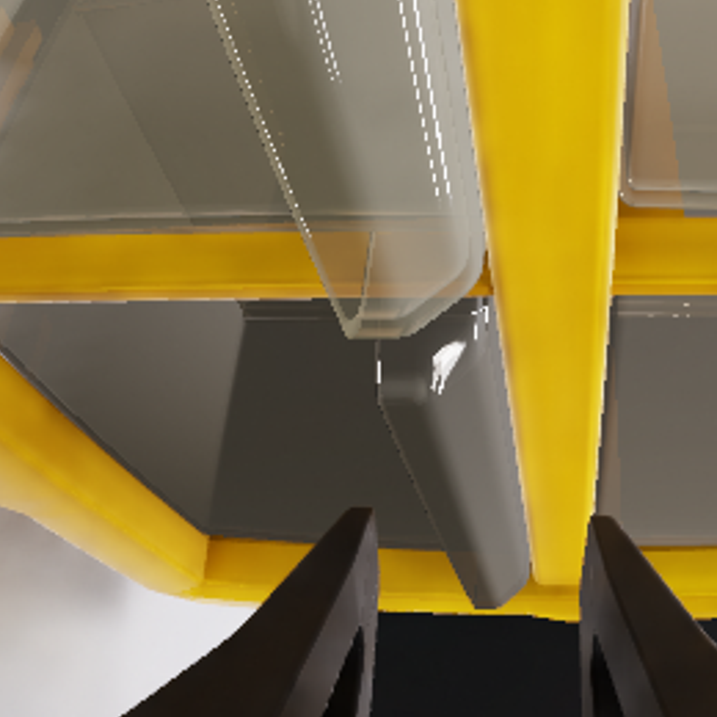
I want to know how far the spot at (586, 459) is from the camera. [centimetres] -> 12.3 cm
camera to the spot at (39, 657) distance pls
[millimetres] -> 180 mm
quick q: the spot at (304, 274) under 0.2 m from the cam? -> yes
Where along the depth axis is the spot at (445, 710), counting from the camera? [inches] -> 46.2 in
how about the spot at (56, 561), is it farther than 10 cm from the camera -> yes
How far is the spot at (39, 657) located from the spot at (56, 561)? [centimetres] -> 2.3 cm
